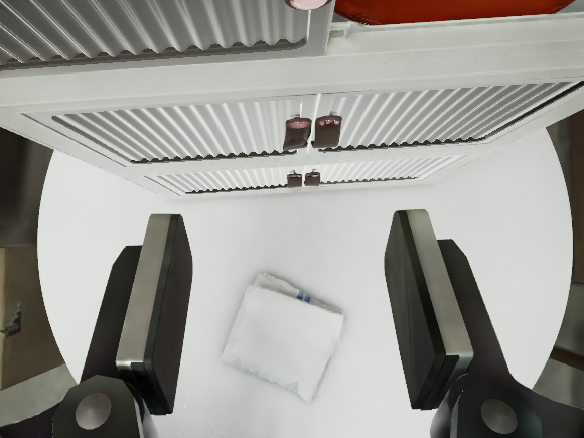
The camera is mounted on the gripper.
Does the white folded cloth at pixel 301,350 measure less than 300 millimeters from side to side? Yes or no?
Yes.
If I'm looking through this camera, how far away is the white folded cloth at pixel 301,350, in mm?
775 millimeters.
